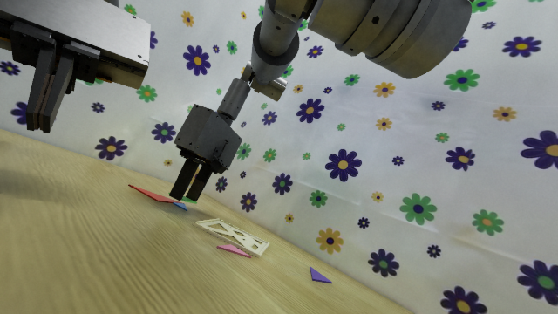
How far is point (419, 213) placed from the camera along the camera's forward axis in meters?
0.52

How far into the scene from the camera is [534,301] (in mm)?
391

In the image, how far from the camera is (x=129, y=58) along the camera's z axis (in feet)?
0.81

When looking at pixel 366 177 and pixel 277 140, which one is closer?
pixel 366 177

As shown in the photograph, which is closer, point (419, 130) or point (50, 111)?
point (50, 111)

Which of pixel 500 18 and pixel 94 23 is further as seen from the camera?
pixel 500 18

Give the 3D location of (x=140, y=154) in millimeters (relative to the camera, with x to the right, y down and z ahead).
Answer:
(-423, -7, 669)

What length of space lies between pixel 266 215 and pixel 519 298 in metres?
0.57

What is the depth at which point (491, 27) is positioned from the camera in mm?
600

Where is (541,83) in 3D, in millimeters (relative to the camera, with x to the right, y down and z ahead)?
(609, -171, 506)

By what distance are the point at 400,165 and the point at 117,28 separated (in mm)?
617

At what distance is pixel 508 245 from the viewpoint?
0.43 meters

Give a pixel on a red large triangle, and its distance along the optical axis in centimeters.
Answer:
(158,198), 44.2 centimeters

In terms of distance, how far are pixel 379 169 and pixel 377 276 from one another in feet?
0.85

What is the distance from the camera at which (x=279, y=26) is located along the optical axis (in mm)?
197

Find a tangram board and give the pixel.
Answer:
(248,239)

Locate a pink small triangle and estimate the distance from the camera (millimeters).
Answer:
(230,247), 337 millimeters

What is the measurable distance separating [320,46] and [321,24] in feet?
2.64

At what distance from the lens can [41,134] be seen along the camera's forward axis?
50.1cm

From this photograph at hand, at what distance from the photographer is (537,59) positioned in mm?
525
